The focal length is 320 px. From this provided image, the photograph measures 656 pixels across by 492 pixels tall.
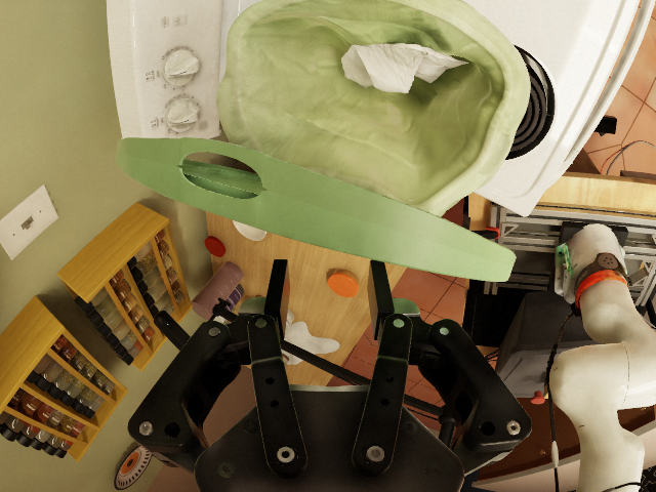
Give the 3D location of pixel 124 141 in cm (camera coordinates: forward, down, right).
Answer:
(16.7, -6.6, -12.8)

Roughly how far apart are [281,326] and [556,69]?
0.482 metres

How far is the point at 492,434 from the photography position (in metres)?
0.083

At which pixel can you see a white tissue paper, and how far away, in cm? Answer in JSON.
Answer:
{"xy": [359, 68], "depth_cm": 36.4}

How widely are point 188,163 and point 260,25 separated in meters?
0.163

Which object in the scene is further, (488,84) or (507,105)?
(488,84)

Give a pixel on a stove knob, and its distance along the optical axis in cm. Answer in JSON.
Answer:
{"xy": [182, 64], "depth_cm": 34.9}

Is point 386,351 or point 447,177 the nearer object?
point 386,351

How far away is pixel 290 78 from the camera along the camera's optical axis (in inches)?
13.59

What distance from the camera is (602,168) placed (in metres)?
1.041

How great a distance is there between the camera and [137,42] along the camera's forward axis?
0.290 meters

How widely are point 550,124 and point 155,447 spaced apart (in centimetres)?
54.7

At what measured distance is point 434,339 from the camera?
0.384 ft

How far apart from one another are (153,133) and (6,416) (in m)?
0.522

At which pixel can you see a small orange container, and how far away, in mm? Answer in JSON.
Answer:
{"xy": [347, 285], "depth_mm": 757}

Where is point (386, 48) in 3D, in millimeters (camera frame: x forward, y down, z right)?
(278, -199, 59)

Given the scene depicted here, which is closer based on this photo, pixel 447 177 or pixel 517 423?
pixel 517 423

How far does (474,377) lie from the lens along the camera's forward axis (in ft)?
0.327

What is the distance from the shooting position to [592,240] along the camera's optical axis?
1.677ft

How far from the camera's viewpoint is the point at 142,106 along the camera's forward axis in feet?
1.164
